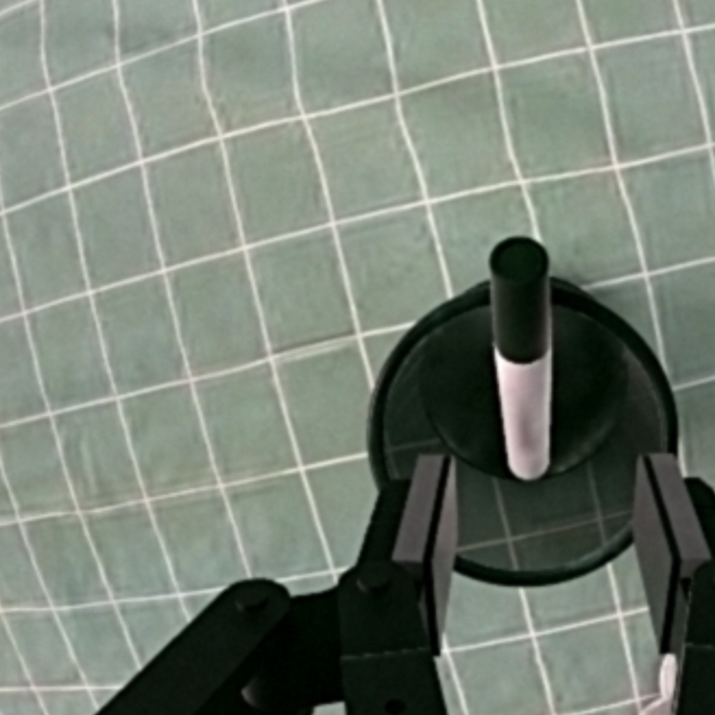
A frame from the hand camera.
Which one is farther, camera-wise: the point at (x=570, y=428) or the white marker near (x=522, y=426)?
the point at (x=570, y=428)

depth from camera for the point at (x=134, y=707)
0.097 meters

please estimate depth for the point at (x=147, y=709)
0.096 meters

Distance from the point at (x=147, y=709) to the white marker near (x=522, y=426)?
0.176 meters

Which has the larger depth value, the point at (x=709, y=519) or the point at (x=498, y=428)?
the point at (x=498, y=428)

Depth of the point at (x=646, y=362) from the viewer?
0.204 meters

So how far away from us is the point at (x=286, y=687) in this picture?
0.116 meters

